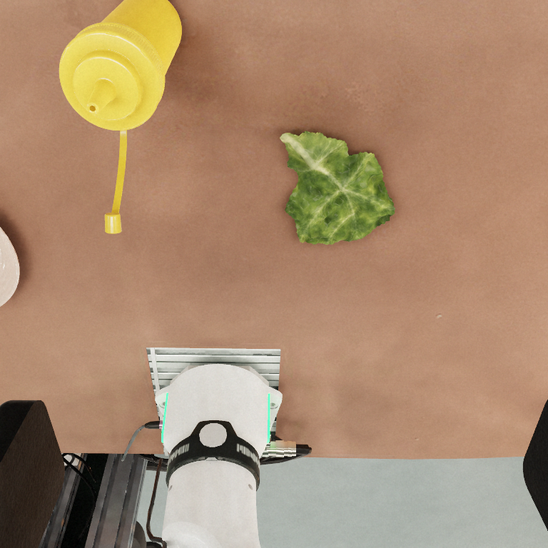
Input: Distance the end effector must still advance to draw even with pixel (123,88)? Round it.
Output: 27 cm
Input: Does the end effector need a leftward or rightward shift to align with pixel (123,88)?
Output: Left
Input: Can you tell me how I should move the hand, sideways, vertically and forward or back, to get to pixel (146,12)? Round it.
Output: Left 10 cm, then up 4 cm, then forward 36 cm
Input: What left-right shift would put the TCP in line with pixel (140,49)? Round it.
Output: Left 9 cm
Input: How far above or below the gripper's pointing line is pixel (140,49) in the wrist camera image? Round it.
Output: Up 3 cm
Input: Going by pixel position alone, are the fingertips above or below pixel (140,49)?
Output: Below
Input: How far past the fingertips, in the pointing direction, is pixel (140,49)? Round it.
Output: 28 cm
